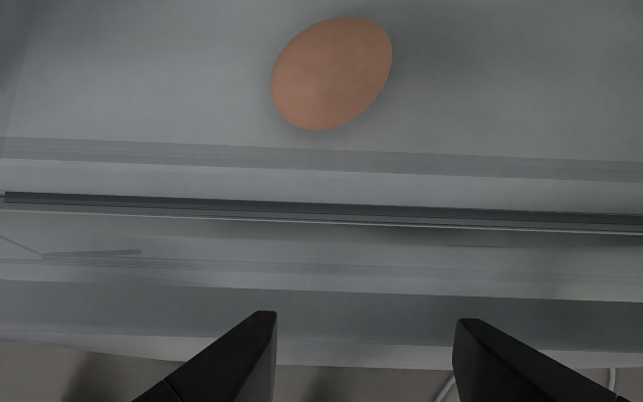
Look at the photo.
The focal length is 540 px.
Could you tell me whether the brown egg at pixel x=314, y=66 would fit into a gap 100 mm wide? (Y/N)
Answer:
Y
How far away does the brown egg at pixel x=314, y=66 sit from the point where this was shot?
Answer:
Approximately 213 mm.
